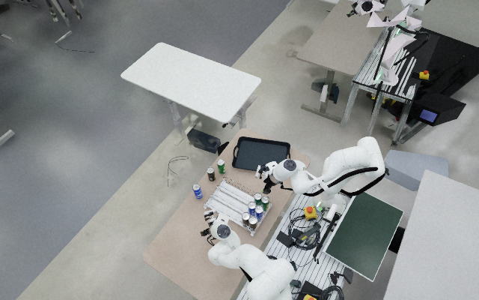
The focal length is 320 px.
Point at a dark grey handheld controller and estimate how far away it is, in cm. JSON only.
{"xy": [302, 236], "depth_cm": 209.0}
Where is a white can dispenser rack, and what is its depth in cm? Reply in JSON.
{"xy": [241, 205], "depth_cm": 212.8}
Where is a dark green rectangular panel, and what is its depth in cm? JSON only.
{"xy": [352, 232], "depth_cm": 208.2}
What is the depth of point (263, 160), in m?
2.33
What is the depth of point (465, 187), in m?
2.18
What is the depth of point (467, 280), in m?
1.84
